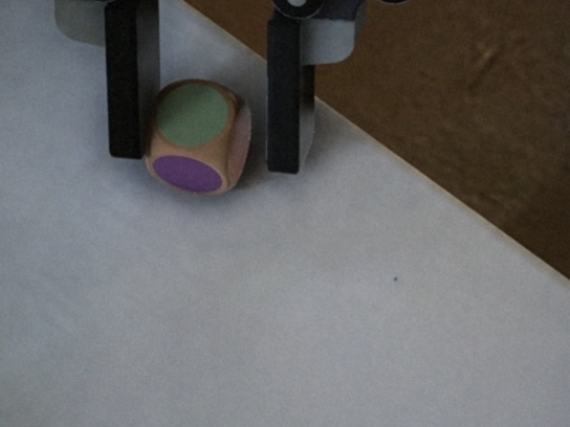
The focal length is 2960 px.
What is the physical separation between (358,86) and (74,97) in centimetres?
127.3

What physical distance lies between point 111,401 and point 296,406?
41 millimetres

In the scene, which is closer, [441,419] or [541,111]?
[441,419]

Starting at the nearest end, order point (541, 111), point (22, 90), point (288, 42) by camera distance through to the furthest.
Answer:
1. point (288, 42)
2. point (22, 90)
3. point (541, 111)

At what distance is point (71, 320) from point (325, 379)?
0.195 ft

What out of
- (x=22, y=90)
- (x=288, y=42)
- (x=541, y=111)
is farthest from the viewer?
(x=541, y=111)

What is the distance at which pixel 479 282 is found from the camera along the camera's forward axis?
0.657m

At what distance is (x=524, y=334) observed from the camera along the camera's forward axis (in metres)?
0.650

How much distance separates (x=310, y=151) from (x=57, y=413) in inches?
3.34

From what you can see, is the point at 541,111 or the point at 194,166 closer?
the point at 194,166

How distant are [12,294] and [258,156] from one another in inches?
2.54

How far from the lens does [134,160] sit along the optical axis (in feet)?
2.236

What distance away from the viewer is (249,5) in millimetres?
2000

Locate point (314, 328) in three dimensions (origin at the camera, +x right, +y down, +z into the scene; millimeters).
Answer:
(7, 25, 656)

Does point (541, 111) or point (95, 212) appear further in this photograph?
point (541, 111)

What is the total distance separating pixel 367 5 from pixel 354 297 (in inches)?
52.79

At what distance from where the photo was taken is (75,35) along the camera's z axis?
2.144ft

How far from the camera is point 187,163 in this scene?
662 millimetres

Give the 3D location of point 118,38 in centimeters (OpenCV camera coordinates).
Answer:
(-3.6, -3.8, 64.8)

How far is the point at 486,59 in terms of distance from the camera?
6.425 ft

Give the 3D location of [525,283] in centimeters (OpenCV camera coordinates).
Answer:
(5.3, 1.5, 65.6)

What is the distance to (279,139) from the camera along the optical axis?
2.140ft

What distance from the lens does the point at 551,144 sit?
1921 millimetres
